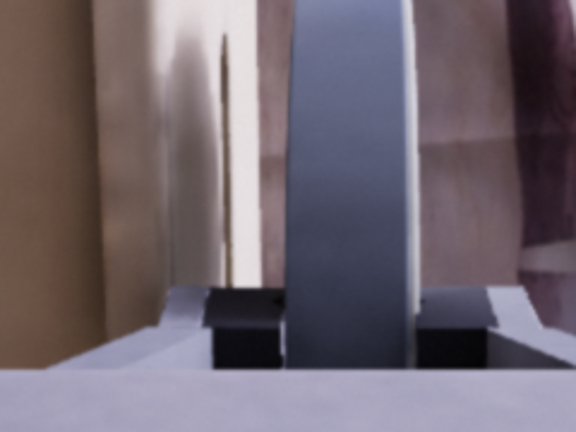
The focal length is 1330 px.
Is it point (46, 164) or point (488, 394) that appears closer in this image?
point (488, 394)

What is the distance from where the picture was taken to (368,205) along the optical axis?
159mm

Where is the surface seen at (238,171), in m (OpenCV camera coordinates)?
(-0.010, -0.009, 0.277)

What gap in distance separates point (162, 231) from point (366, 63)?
0.119 feet

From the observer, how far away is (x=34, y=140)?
7.31 inches

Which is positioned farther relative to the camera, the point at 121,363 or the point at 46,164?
the point at 46,164

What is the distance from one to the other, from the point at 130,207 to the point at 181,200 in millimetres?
13

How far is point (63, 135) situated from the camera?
18.5 cm

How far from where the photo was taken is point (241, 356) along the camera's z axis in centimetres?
15.6

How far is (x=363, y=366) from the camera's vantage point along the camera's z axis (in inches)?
6.28

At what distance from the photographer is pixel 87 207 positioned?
18.8cm

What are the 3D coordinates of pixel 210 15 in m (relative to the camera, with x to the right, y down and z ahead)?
(-0.013, -0.034, 0.223)

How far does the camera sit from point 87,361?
14.3 cm

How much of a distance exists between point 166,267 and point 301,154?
3.0 centimetres

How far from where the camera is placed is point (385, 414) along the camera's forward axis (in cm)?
11.1

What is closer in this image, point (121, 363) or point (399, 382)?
point (399, 382)

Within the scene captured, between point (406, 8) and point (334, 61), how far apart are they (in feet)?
0.052
